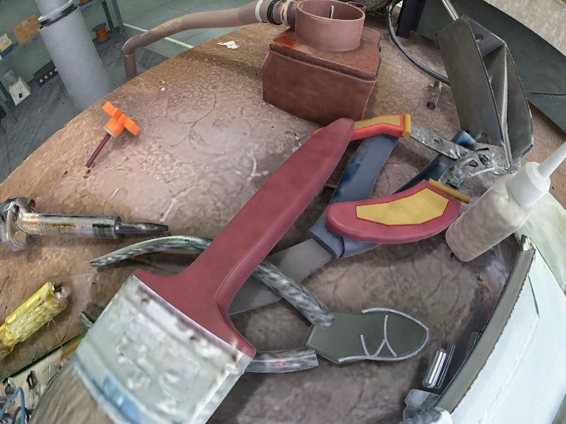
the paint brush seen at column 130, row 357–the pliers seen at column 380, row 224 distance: 4.5 inches.
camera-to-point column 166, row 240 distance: 4.8 inches.
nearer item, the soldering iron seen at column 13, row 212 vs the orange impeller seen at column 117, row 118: The soldering iron.
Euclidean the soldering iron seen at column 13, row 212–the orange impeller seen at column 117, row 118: 3.7 inches.
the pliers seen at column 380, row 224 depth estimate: 4.7 inches.
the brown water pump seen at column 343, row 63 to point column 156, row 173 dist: 5.2 inches.
